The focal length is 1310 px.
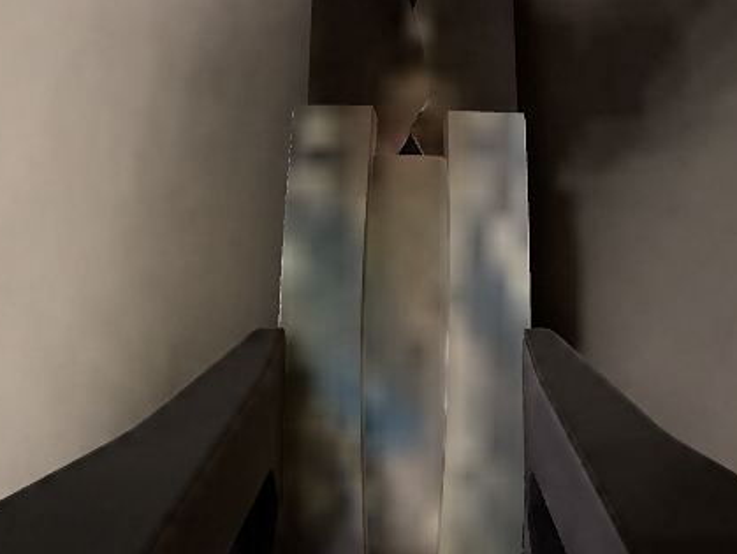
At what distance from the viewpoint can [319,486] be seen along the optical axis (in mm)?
123

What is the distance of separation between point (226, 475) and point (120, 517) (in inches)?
0.68

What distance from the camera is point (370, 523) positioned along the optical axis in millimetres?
124

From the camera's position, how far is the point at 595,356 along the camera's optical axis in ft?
0.465

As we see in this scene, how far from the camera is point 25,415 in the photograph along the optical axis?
14.3 cm

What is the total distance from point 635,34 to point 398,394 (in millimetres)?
54

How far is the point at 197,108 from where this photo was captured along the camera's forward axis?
5.94 inches

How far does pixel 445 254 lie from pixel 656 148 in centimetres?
3.3

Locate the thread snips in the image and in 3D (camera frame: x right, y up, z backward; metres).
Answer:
[401, 347], at (0.003, -0.007, -0.128)

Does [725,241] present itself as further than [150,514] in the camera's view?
Yes

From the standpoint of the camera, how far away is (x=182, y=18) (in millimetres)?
154

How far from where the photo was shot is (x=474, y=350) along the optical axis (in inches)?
4.93

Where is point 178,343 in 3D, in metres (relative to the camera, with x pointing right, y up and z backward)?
(-0.021, -0.007, -0.144)

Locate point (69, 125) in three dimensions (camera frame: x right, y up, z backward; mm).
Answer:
(-34, 17, -151)

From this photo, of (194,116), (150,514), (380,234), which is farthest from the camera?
(194,116)

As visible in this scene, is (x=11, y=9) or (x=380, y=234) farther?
(x=11, y=9)

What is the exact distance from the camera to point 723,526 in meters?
0.075

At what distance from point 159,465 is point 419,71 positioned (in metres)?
0.063
